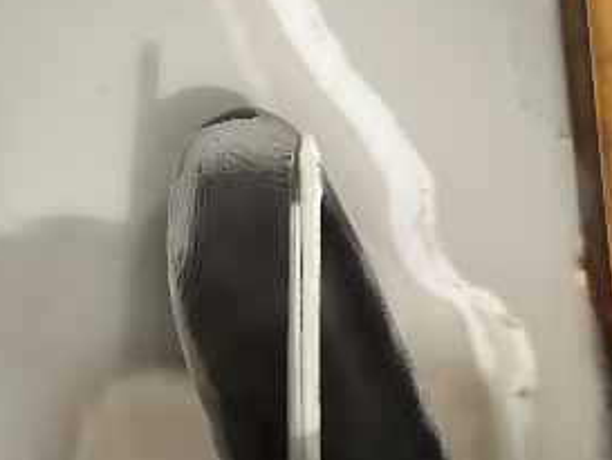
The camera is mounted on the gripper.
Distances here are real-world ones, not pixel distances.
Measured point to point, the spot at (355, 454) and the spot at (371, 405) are 0.3 in apart.
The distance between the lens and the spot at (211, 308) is 6.3 in.
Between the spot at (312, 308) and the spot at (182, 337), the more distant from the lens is the spot at (182, 337).
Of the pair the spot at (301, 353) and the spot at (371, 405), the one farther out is the spot at (371, 405).
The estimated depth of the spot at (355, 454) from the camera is 5.9 in.
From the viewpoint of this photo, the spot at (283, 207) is 6.4 in away.
